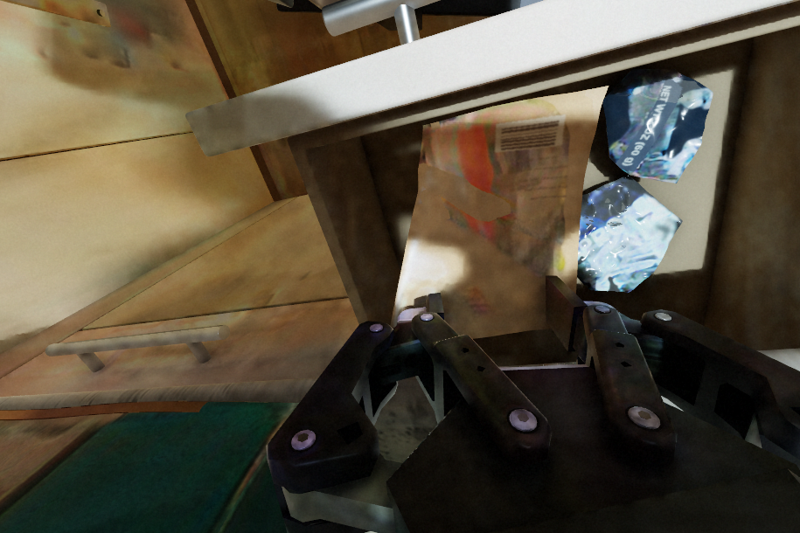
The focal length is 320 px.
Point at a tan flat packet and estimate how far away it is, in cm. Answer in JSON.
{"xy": [476, 167], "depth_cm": 14.2}
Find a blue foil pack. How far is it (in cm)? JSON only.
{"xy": [652, 107], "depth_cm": 16.8}
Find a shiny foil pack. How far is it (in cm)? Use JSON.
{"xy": [611, 261], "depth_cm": 20.5}
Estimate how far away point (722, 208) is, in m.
0.213
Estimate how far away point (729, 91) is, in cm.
18.4
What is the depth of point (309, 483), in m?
0.069
